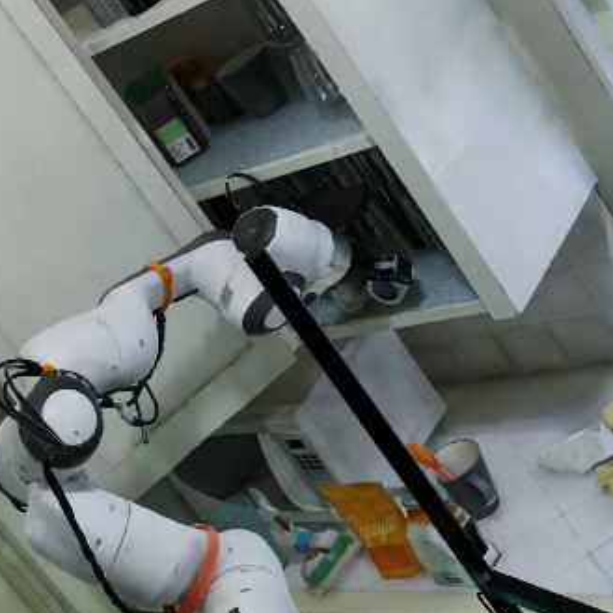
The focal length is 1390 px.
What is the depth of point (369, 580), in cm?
224.5
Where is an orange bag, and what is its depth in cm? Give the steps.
Location: (371, 505)
Opposite edges: (348, 482), (415, 575)
Size in the image = sqrt((415 - 348)**2 + (575 - 482)**2) = 115 px
Actual size ~ 18.1 cm
Depth = focal length * actual size / size in the image = 1390 * 18.1 / 115 = 218.8 cm
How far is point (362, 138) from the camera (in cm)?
191.0
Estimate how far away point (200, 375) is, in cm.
220.9
